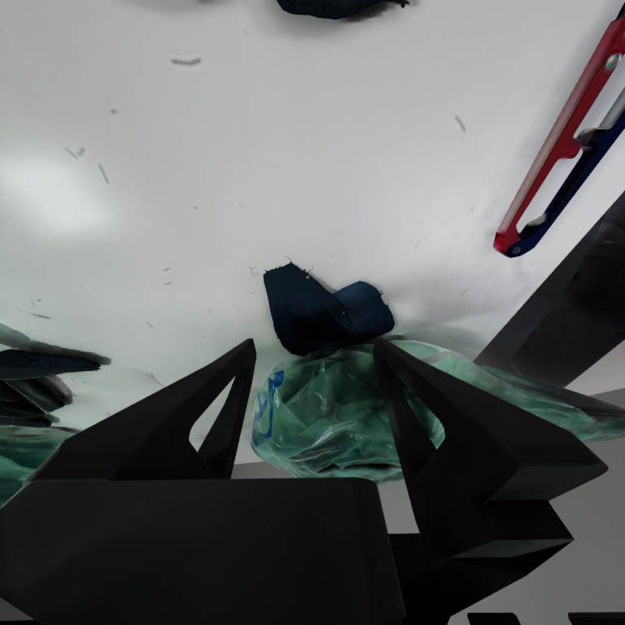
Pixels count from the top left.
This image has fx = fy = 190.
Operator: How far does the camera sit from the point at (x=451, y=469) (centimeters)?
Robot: 5.6 cm.
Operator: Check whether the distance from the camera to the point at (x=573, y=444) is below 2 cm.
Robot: No.
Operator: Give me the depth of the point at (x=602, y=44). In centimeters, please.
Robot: 6.6 cm.
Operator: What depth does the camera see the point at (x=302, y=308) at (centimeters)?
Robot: 12.6 cm.
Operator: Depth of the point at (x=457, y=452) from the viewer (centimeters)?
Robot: 5.3 cm.
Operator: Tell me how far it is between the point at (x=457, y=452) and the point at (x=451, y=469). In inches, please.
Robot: 0.3 in.
